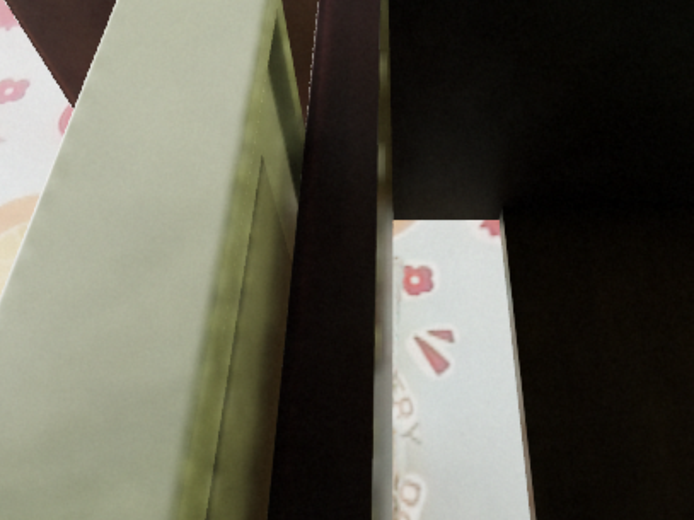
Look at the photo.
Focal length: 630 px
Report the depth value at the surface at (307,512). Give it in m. About 0.080 m
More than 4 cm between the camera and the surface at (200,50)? Yes
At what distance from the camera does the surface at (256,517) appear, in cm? About 8.7 cm
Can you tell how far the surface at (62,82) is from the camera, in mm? About 260 mm
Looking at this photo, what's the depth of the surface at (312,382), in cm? About 8.8 cm
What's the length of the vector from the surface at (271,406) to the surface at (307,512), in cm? About 2.1 cm
